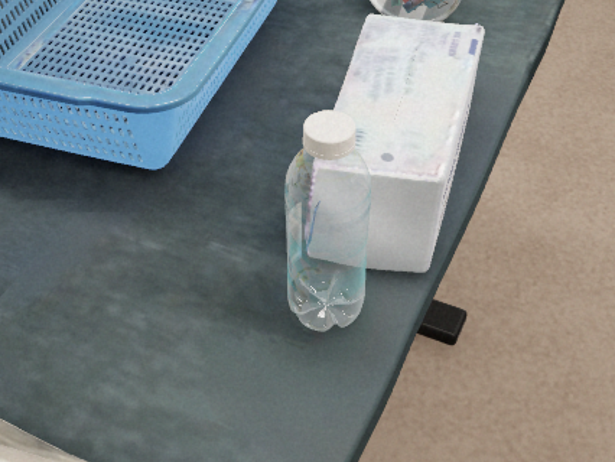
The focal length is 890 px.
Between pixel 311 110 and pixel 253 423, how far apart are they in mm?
319

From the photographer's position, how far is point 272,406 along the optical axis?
1.863 feet

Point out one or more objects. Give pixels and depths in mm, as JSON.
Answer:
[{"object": "clear water bottle", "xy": [338, 247], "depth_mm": 542}]

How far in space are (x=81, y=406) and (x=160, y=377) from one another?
0.168 ft

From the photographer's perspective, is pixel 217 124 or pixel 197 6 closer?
pixel 217 124

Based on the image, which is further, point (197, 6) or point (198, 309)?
point (197, 6)

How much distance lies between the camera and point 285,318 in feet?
2.026

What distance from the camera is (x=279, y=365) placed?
0.589m

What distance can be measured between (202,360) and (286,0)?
454mm

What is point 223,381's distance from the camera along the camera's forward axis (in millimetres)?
581

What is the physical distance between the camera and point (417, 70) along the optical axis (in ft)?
2.182

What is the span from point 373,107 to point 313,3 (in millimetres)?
310

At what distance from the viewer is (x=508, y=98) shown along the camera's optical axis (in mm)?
793

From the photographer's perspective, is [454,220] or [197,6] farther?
[197,6]

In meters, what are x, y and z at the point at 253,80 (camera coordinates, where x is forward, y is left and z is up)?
(0.813, 0.049, 0.138)

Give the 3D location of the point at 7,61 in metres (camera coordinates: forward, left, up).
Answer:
(0.816, 0.270, 0.154)

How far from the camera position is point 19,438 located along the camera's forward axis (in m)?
0.535

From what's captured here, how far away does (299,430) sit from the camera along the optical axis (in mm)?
555
